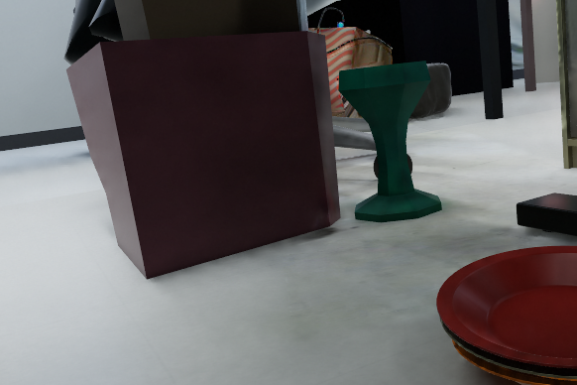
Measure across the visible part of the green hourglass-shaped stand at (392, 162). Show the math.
True span ≈ 21.1 cm
Edges: (382, 65), (399, 220)
Apparent span = √((399 − 382)² + (220 − 65)²) = 156 px
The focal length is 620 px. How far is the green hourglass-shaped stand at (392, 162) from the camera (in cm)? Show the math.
Depth = focal length × true span ÷ apparent span = 620 × 21.1 ÷ 156 = 83.9 cm
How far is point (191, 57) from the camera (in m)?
0.718
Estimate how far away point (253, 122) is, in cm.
78.3
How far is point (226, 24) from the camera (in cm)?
79.2
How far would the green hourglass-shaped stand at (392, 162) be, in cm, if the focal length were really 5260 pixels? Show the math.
Depth = focal length × true span ÷ apparent span = 5260 × 21.1 ÷ 156 = 711.4 cm
